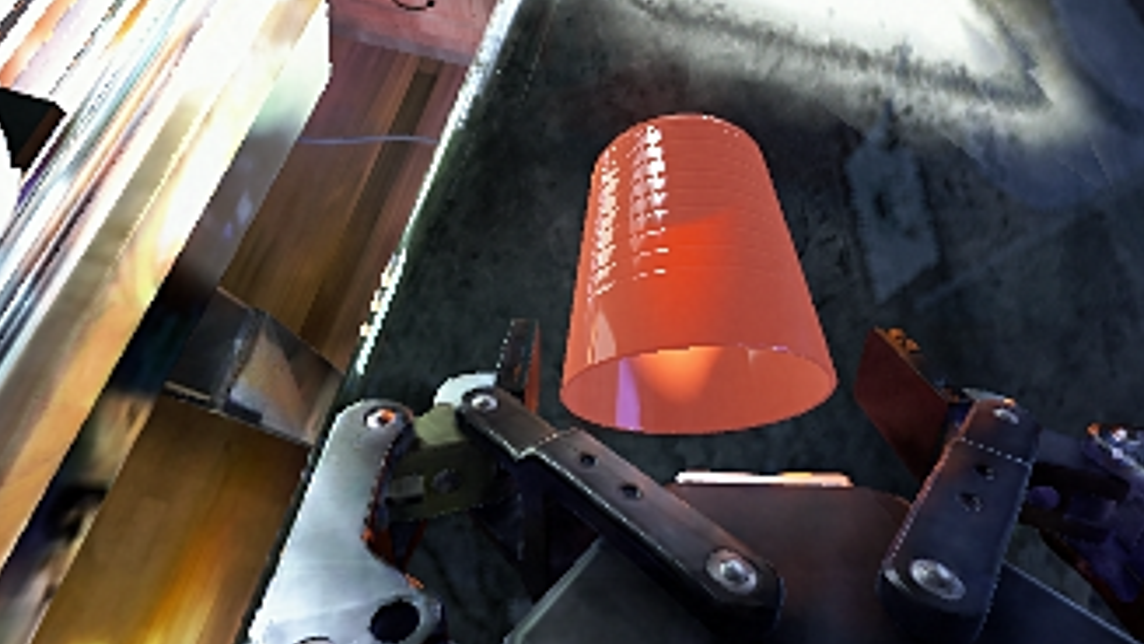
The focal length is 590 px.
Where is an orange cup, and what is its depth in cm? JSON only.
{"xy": [673, 278], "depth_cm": 14.7}
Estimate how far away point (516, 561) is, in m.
0.108
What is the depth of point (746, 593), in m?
0.071
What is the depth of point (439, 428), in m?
0.114
